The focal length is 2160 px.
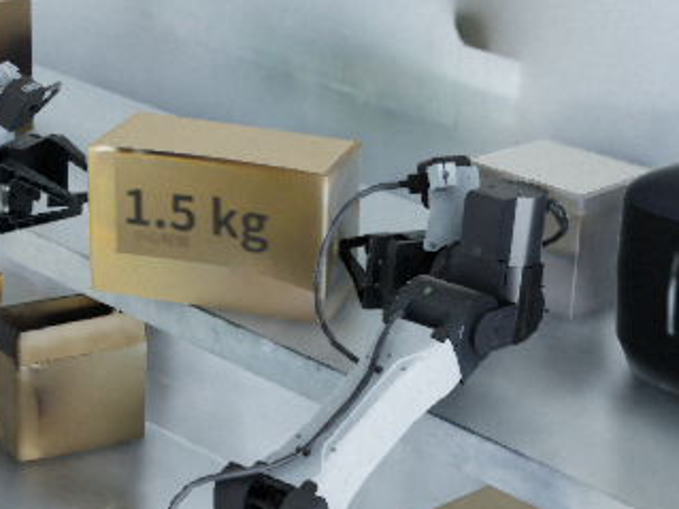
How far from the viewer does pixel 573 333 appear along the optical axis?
189.8cm

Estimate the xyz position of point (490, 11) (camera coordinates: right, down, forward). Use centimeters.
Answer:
(14.8, -23.7, 212.1)

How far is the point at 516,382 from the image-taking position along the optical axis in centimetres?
178.5

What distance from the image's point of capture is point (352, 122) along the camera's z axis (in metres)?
2.299

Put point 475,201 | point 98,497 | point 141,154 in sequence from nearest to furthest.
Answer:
point 475,201
point 141,154
point 98,497

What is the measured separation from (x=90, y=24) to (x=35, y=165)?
629mm

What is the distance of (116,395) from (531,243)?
945 millimetres

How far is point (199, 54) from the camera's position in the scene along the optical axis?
2465 mm

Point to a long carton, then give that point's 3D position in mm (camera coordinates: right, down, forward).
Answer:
[254, 201], at (-73, -46, 1862)

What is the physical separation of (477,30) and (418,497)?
20.65 inches

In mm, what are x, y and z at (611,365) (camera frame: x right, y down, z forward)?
(231, 94, 1832)

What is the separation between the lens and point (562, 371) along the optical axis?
1813 millimetres

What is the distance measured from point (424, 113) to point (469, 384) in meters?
0.506

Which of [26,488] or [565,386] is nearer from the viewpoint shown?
[565,386]

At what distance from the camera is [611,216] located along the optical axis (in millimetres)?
1933

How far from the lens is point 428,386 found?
1.667m

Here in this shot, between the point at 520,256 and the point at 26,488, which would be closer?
the point at 520,256

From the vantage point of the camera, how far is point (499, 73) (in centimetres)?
212.9
